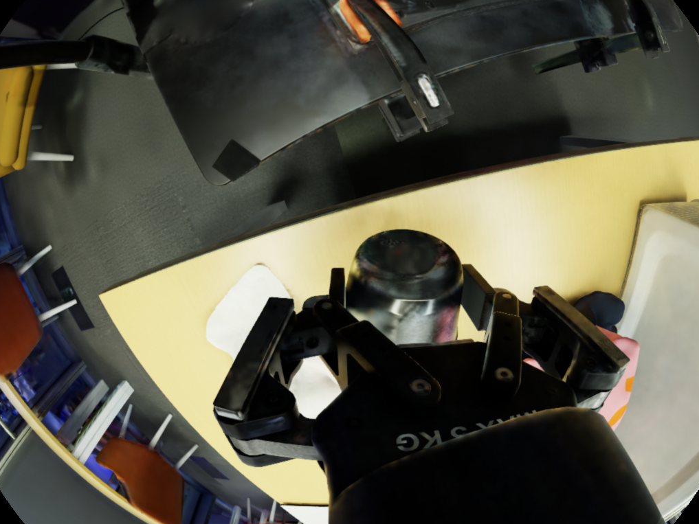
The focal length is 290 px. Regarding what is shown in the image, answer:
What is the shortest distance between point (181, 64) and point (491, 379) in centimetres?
26.8

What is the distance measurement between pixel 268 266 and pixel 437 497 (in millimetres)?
251

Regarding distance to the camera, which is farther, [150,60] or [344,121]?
[344,121]

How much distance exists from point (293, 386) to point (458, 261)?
0.204m

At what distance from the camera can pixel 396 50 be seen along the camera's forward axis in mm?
124

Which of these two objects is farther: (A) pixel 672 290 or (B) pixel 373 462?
(A) pixel 672 290

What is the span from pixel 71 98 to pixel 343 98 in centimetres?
162.3

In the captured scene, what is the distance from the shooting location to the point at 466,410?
6.8cm

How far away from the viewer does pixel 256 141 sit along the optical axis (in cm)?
18.7

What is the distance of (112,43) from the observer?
12.4cm

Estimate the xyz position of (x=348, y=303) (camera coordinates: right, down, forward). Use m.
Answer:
(-0.001, 0.023, 0.155)

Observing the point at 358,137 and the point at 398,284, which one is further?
the point at 358,137

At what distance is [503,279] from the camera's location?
0.263 metres

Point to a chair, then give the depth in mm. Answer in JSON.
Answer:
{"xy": [146, 495], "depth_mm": 949}

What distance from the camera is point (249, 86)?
6.71 inches

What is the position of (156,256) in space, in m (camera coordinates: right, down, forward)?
(-0.853, -0.025, 1.073)

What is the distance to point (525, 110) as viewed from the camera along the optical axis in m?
0.806

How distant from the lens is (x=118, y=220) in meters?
1.009
